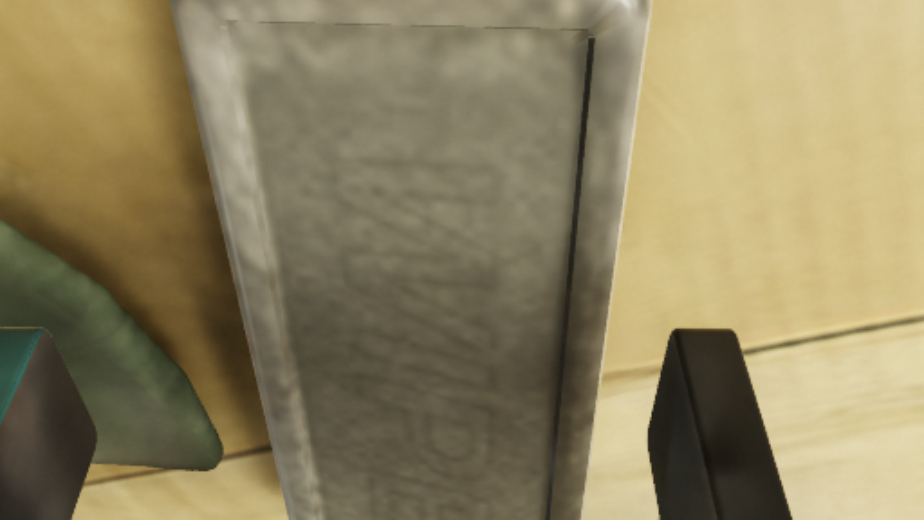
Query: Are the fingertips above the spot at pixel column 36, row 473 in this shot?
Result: yes
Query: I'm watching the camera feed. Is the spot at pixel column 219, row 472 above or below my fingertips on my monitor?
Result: below
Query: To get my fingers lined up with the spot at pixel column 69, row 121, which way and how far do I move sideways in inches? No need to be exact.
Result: left by 2
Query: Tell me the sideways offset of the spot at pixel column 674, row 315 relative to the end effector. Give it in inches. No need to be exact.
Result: right by 2
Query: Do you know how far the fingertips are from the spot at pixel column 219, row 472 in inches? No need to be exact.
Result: 4
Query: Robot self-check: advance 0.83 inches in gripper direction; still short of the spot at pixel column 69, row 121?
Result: yes
